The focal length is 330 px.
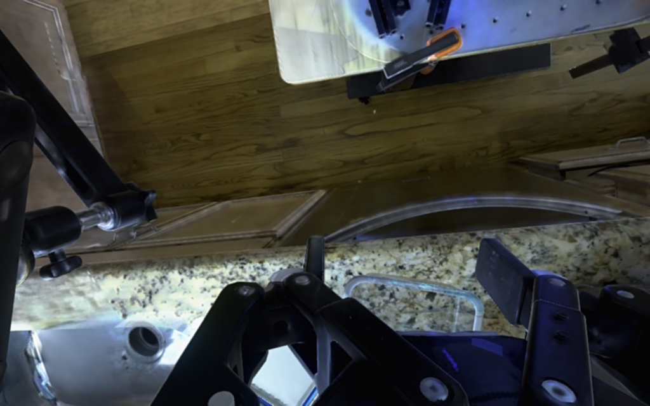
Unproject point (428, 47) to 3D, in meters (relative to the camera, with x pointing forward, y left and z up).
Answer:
(0.442, -0.137, 0.205)

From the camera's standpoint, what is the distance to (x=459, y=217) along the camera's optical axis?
1.931ft

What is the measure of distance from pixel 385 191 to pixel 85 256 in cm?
76.0

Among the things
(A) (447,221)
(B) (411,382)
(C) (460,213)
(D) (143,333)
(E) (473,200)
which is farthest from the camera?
(D) (143,333)

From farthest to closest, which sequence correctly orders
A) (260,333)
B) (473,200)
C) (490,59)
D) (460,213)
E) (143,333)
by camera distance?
(490,59) → (143,333) → (460,213) → (473,200) → (260,333)

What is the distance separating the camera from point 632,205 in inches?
21.32

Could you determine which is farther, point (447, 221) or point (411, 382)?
point (447, 221)

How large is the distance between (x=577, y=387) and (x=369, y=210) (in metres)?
0.69

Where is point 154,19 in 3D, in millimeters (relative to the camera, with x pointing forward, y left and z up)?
(1387, 706, 762)

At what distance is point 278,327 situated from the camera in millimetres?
109

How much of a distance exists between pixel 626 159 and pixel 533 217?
54.7 cm

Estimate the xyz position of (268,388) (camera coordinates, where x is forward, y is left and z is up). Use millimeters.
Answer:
(537, 91, -298)

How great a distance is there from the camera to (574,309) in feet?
0.30

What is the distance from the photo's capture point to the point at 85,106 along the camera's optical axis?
4.488 ft

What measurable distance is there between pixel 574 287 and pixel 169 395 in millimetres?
123

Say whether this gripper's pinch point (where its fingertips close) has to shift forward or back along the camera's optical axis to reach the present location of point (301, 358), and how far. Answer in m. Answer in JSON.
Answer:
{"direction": "back", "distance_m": 0.056}

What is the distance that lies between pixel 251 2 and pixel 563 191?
4.086 feet

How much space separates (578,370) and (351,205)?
79.0 cm

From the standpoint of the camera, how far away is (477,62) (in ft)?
3.74

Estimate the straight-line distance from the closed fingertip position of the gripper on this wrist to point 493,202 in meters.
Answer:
0.41

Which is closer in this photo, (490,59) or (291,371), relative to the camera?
(291,371)

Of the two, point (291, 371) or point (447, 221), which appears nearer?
point (291, 371)

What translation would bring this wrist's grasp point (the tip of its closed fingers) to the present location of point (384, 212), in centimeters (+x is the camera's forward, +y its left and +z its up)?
(38.4, -6.1, 0.7)

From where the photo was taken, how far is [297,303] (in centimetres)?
10.5

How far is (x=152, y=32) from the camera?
1.40 meters

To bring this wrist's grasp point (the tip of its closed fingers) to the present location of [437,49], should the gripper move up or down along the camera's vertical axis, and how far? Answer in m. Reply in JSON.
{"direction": "up", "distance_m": 0.226}

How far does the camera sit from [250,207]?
115.2 cm
